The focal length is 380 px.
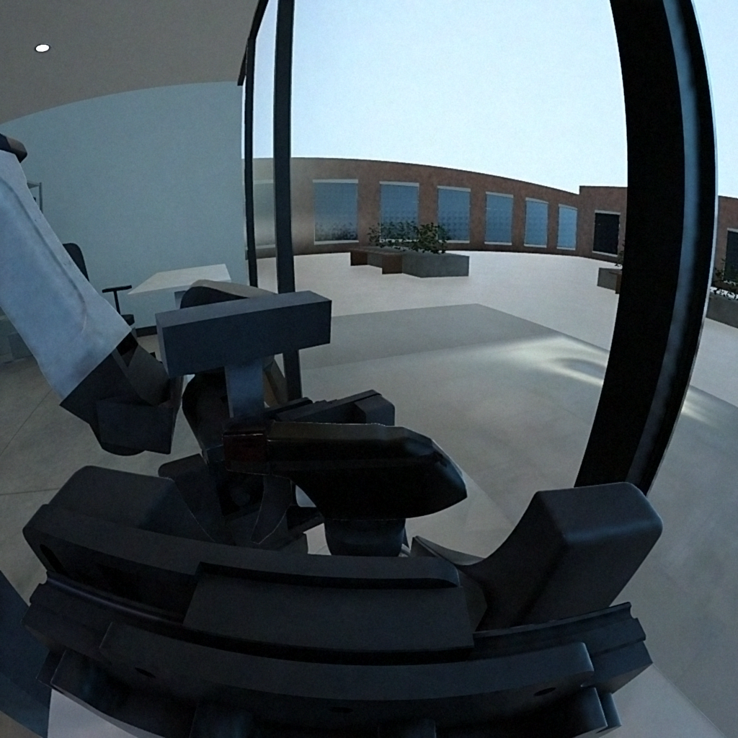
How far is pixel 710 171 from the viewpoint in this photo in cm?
16.0

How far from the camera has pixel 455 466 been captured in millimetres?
132

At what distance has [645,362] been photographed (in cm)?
21.7

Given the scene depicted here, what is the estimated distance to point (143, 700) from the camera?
28 mm

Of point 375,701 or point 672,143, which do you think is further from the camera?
point 672,143

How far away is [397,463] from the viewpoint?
0.123m

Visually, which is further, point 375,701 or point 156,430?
point 156,430

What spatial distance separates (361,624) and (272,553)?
0.013m

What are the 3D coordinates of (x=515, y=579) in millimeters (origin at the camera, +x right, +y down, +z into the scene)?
(24, 34, 52)

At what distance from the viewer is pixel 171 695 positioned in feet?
0.092

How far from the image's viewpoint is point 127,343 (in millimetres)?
241

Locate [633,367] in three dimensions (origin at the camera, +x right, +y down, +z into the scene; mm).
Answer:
(191, -1, 228)

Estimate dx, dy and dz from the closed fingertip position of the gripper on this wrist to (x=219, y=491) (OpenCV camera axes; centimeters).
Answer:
(-7.8, -0.7, 4.0)

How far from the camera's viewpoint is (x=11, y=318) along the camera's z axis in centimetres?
16.6

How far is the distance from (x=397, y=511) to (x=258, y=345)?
106mm

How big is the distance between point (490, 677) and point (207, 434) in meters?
0.222

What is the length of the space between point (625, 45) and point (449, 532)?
0.428m

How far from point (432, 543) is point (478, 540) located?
0.705 ft

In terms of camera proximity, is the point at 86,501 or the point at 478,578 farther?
the point at 478,578

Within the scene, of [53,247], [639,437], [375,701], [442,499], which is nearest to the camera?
[375,701]

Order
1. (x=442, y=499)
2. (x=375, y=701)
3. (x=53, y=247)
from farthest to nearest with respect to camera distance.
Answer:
(x=53, y=247), (x=442, y=499), (x=375, y=701)

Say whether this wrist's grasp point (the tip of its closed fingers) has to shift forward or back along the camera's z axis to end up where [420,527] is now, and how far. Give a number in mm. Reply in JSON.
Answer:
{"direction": "forward", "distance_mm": 175}

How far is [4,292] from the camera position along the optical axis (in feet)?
0.520

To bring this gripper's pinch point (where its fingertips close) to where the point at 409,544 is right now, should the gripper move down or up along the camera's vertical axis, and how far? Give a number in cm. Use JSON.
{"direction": "down", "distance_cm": 7.9}

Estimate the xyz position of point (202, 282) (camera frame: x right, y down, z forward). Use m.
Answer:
(-0.110, -0.057, 0.229)

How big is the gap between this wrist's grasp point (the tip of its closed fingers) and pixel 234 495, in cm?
7.4

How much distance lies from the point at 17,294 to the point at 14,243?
0.033 meters
